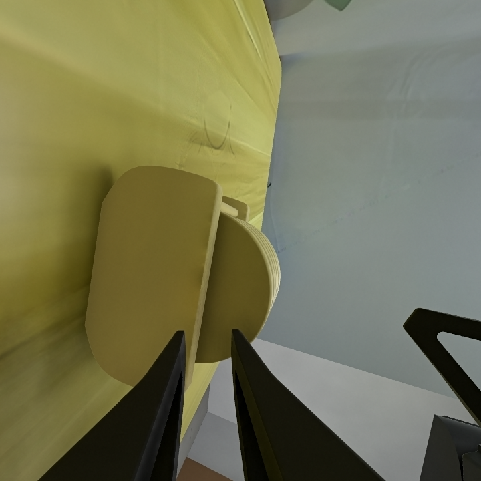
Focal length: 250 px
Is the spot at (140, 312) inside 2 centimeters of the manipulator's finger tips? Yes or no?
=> no
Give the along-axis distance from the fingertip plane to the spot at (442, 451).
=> Roughly 9.0 centimeters ahead of the tips.
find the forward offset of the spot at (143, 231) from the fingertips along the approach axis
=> 3.7 centimeters.
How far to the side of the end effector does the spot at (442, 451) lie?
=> I'd say 28.1 centimeters to the right.
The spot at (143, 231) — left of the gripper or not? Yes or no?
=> yes
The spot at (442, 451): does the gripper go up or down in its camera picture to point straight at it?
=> It has to go down to point at the spot at (442, 451).
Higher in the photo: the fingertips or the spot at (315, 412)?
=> In the photo, the fingertips appear higher than the spot at (315, 412).
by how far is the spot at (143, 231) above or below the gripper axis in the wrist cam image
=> You need 3.5 centimeters up.
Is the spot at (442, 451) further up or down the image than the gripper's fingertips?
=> In the image, the spot at (442, 451) appears further down.
